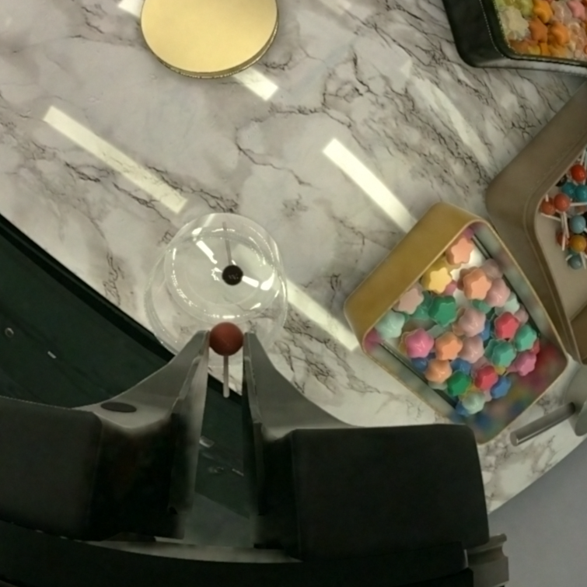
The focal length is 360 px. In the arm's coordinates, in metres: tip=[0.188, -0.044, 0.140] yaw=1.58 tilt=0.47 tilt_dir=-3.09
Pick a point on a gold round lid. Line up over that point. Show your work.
Gold round lid: pixel (221, 28)
Where the gripper would land: (238, 243)
Offset right in the picture ≈ -0.015 m
Offset up in the picture ≈ 0.139 m
Picture right, in the arm's axes = (cos(yaw), sin(yaw)) = (cos(1.58), sin(1.58)) = (-0.009, 1.000)
Picture up, in the arm's axes = (-sin(yaw), cos(yaw)) = (-1.000, -0.009)
Move = offset right · picture right + offset up · picture up = -0.015 · (-0.009, 1.000) + 0.139 · (-1.000, -0.009) = (-0.139, -0.016) m
Goal = tip + move = (0.188, -0.044) + (-0.139, -0.016) = (0.049, -0.060) m
Distance to move = √((-0.139)² + (-0.016)²) = 0.140 m
Lined up to begin with (within 0.02 m)? 0.140 ≥ 0.02, so no
